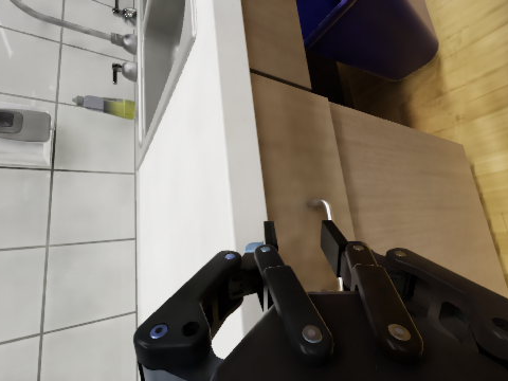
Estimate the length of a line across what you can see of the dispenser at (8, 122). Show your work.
Physical size ≈ 7.1 cm
Endpoints: (7, 139), (10, 109)
Size in the image = √((10 − 7)² + (139 − 109)²) = 30 px
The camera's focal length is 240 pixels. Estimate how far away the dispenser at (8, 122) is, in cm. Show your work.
Distance = focal length × physical size / size in the image = 240 × 7.1 / 30 = 56.8 cm
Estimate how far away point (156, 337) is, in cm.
7.4
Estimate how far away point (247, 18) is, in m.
0.321
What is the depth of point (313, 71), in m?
1.051
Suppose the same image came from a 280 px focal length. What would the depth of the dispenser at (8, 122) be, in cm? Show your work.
Distance = focal length × physical size / size in the image = 280 × 7.1 / 30 = 66.3 cm
